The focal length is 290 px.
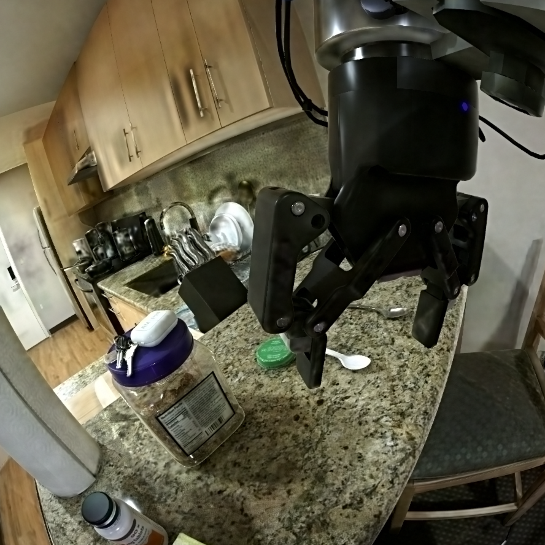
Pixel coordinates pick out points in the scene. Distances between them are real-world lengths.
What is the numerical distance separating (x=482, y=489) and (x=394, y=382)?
3.519 ft

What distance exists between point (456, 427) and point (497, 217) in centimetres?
63.0

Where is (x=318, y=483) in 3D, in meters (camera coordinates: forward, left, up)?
(0.266, -0.052, -0.243)

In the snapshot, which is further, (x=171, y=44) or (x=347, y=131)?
(x=171, y=44)

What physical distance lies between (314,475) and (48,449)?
13.85 inches

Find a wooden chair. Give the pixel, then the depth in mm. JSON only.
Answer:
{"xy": [486, 436], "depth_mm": 472}

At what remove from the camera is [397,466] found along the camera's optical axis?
254 millimetres

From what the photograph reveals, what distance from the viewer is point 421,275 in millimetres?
169

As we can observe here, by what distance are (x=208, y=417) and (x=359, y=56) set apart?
0.377 m

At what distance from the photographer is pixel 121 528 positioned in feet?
0.554

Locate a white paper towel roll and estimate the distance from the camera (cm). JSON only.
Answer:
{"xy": [29, 420], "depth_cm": 23.9}

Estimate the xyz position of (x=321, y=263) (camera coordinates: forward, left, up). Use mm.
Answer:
(140, -24, 4)

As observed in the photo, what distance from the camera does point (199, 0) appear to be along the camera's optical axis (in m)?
0.602

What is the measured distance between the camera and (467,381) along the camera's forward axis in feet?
2.056

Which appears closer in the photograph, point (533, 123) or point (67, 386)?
point (533, 123)

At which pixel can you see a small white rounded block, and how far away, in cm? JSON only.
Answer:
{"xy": [144, 336], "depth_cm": 29.0}

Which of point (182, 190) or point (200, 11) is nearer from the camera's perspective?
point (200, 11)

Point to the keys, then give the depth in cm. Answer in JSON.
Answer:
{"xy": [125, 348], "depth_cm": 29.1}

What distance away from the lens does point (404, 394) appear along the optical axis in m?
0.346

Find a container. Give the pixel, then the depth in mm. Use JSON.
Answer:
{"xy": [194, 390], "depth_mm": 308}

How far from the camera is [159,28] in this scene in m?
0.751

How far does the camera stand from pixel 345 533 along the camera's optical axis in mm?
199
